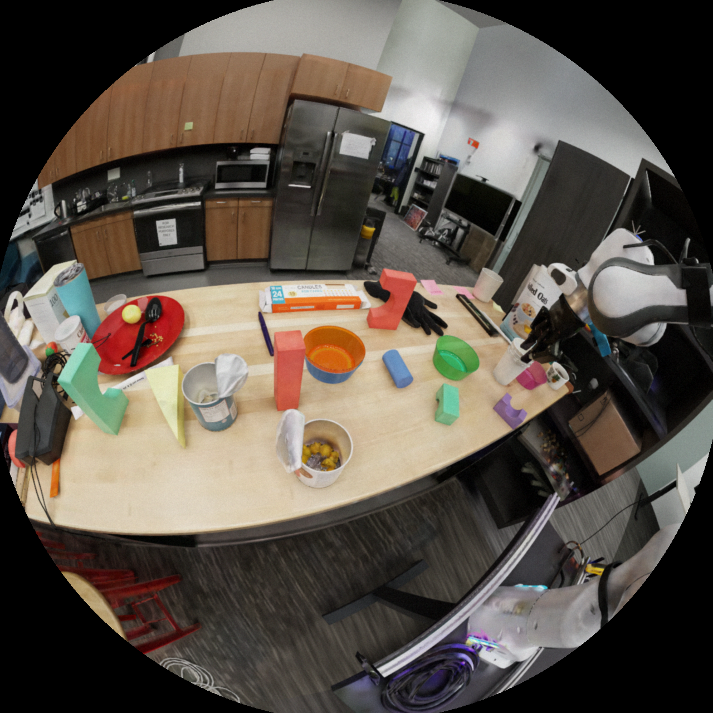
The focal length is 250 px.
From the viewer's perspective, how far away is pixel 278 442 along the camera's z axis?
0.306 meters

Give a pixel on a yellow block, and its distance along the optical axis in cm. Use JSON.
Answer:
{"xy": [170, 376], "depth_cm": 35.3}

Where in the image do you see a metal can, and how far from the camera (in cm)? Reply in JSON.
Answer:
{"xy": [224, 376], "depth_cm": 31.5}

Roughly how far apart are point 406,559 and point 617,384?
1.509 m

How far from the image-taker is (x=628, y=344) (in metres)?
0.791

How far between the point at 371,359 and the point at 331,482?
28.7 centimetres

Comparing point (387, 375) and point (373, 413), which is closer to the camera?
point (373, 413)

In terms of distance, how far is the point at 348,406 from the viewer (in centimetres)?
45.2

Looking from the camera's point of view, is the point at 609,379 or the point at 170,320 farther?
the point at 609,379

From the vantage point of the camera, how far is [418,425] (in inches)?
18.02

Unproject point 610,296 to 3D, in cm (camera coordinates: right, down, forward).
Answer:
(28.8, -6.8, 17.5)

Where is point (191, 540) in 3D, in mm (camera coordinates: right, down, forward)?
(-768, 856, 771)

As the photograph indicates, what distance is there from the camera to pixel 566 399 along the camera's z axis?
1065 millimetres

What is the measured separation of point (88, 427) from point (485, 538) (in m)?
1.891

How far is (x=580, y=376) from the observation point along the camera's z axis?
1.103 m

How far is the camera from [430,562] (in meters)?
1.030

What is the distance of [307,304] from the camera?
59.6 centimetres

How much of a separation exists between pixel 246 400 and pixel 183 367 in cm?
15.5

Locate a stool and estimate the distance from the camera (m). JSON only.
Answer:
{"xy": [179, 578], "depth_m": 0.636}

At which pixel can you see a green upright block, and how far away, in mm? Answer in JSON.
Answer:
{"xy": [112, 407], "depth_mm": 275}

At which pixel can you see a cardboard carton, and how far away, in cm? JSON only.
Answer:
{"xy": [620, 423], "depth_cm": 62.6}

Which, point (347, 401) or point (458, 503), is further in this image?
point (458, 503)
